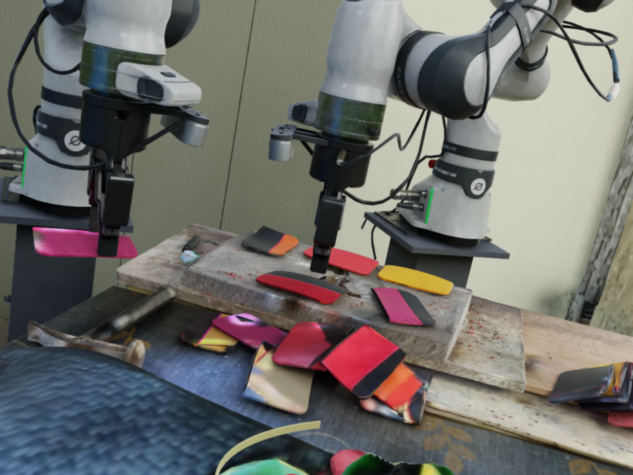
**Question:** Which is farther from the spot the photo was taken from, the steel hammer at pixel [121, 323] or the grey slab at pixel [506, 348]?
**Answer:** grey slab

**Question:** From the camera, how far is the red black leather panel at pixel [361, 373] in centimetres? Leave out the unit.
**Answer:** 84.8

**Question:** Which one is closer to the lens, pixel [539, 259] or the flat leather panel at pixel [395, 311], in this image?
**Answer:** flat leather panel at pixel [395, 311]

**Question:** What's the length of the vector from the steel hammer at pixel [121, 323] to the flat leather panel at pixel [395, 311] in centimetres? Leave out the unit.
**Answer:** 35.8

